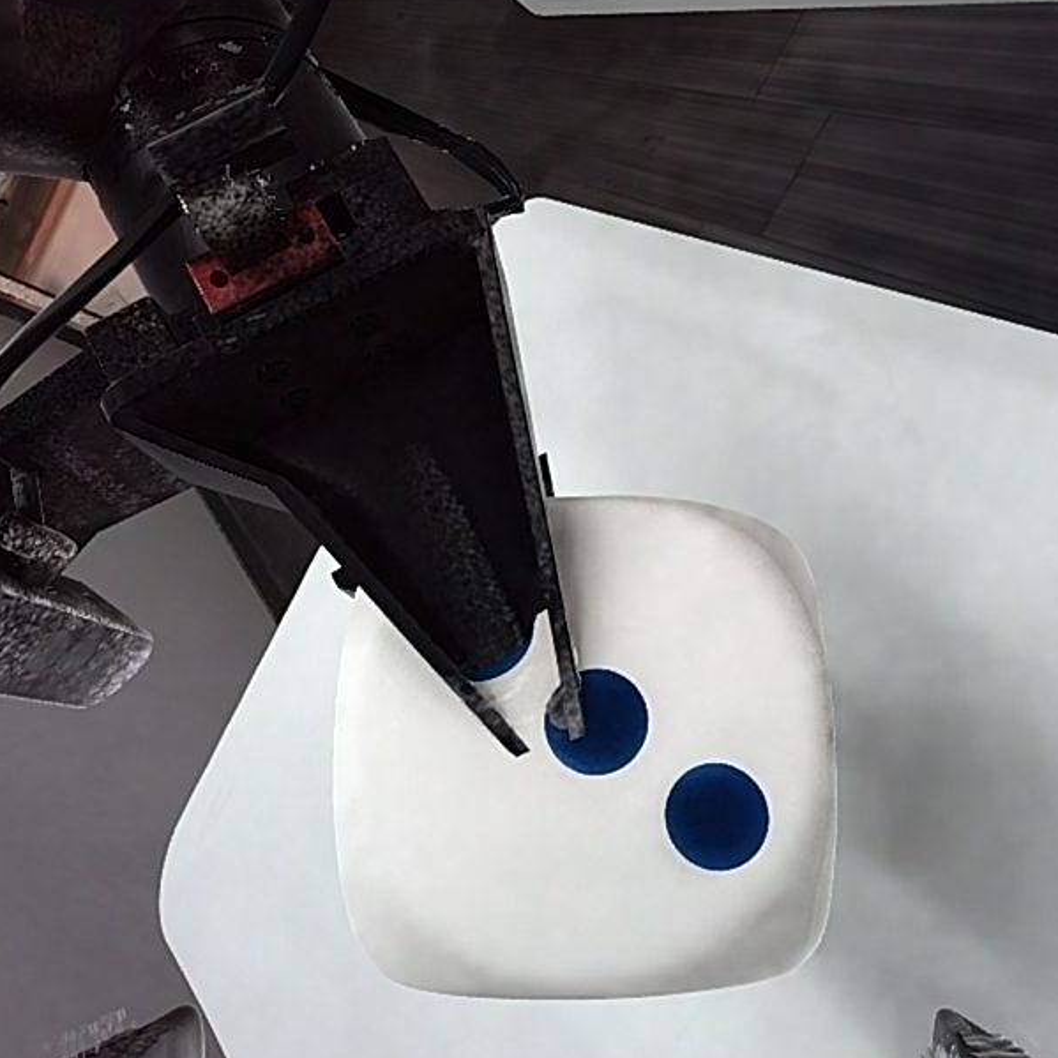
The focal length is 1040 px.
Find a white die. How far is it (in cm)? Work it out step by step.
Location: (652, 903)
Opposite edges: (585, 496), (585, 999)
Apparent size = 999 - 496 = 503 px
Actual size ≈ 7.9 cm
Distance from the camera = focal length × actual size / apparent size = 1040 × 7.9 / 503 = 16.3 cm
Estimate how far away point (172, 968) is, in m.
1.017
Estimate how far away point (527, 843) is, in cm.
16.2
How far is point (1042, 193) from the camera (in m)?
1.142
